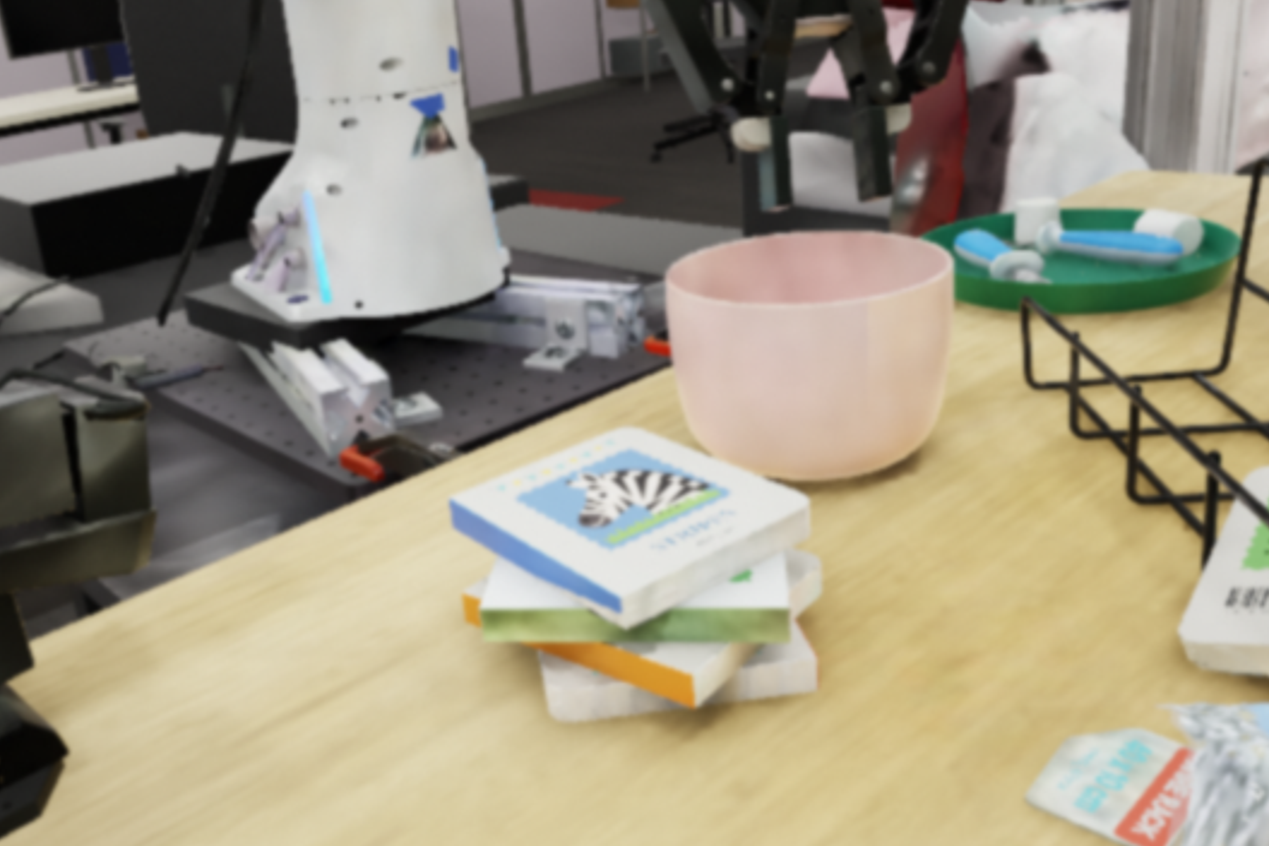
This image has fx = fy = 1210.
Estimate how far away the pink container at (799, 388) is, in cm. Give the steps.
Physical span ~ 11.7 cm
Opposite edges: (673, 355), (948, 355)
Apparent span = 948 - 673 = 275 px
Depth = focal length * physical span / apparent span = 1210 * 11.7 / 275 = 51.5 cm
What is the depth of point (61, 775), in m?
0.409
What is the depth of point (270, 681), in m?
0.447
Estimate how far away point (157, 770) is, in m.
0.405
